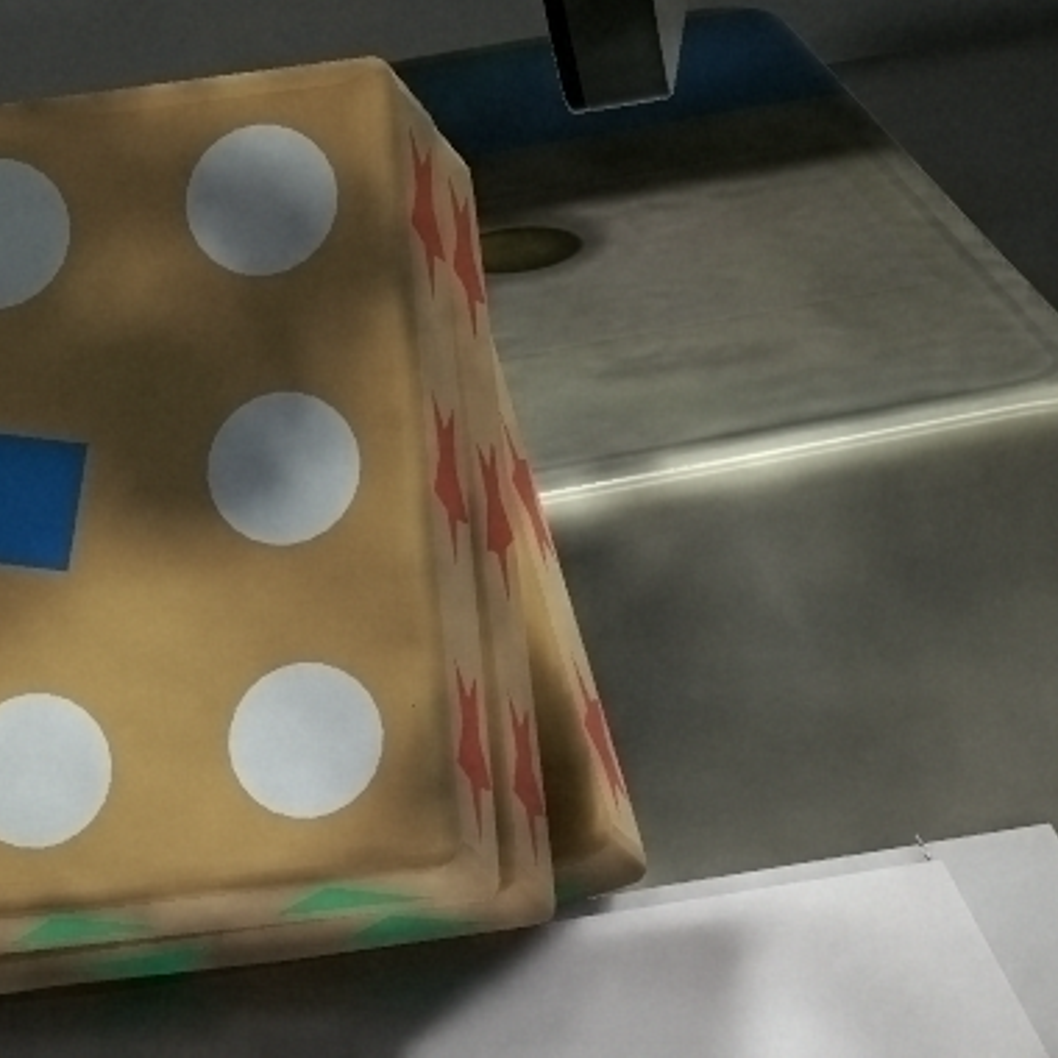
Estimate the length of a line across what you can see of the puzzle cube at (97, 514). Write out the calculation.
Real size: about 6.2 cm
Opposite edges: (43, 100), (157, 974)
Apparent size = sqrt((157 - 43)^2 + (974 - 100)^2) = 881 px
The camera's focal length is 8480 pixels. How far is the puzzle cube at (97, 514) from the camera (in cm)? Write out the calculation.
Distance from the camera = focal length * real size / apparent size = 8480 * 6.2 / 881 = 59.7 cm
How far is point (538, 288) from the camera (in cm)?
70.9
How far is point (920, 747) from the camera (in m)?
0.678
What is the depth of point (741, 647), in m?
0.672
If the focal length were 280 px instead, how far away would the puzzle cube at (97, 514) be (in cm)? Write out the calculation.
Distance from the camera = focal length * real size / apparent size = 280 * 6.2 / 881 = 2.0 cm
